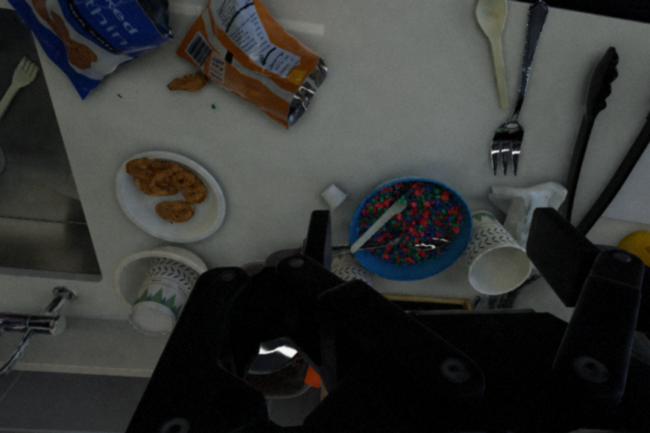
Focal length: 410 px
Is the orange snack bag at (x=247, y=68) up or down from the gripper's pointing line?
up
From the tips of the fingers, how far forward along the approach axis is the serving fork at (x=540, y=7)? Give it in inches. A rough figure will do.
15 inches
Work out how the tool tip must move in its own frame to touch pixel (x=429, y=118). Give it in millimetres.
right 76 millimetres, down 43 millimetres, forward 401 millimetres
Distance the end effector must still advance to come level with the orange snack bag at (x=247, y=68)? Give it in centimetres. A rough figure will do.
32 centimetres
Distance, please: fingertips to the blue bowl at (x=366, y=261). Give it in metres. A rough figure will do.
0.44 metres
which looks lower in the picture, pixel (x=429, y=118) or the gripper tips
the gripper tips
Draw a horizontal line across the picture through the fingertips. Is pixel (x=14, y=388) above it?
no
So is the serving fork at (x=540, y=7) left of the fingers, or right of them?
right
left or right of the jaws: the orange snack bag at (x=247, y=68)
left
